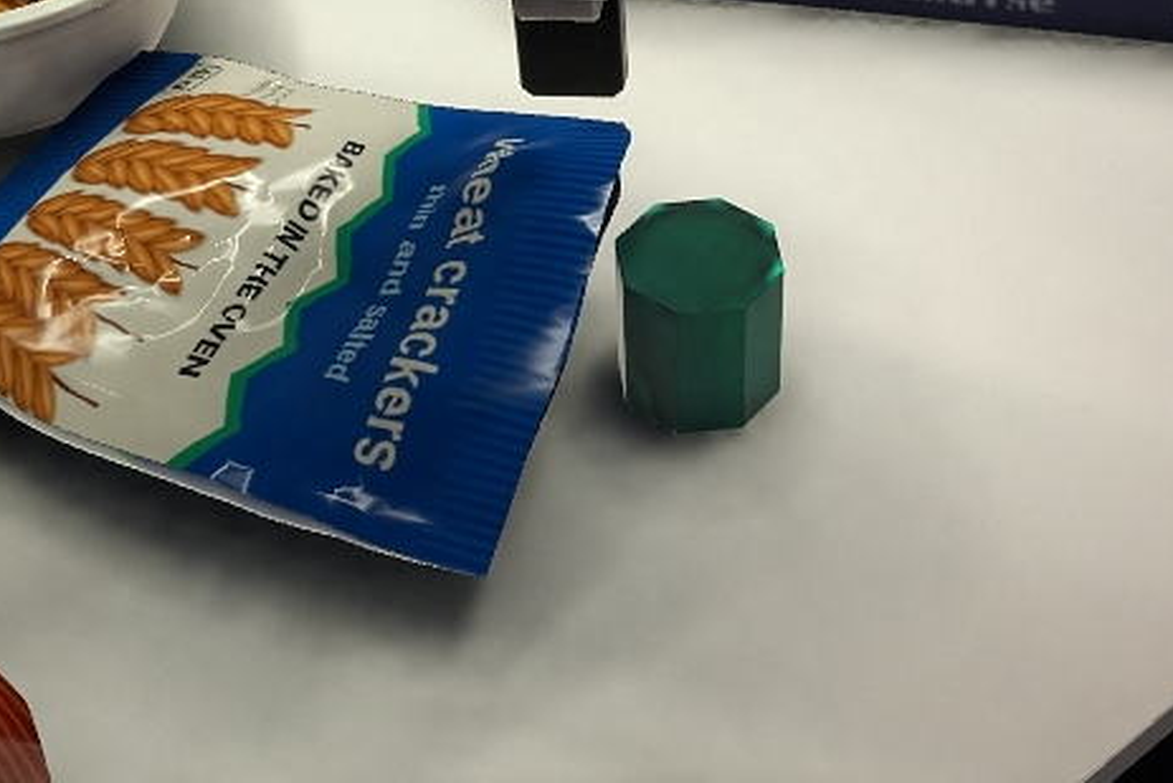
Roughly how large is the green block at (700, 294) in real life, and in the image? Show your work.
True span ≈ 5.4 cm
Endpoints: (700, 200), (700, 430)
Apparent span = 430 - 200 = 230 px
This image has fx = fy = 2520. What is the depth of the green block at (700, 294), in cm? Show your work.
Depth = focal length * true span / apparent span = 2520 * 5.4 / 230 = 59.2 cm
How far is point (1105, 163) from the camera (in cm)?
65.8
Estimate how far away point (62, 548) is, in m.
0.584
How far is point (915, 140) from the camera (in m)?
0.671
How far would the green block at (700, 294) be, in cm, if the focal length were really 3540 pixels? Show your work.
Depth = focal length * true span / apparent span = 3540 * 5.4 / 230 = 83.1 cm
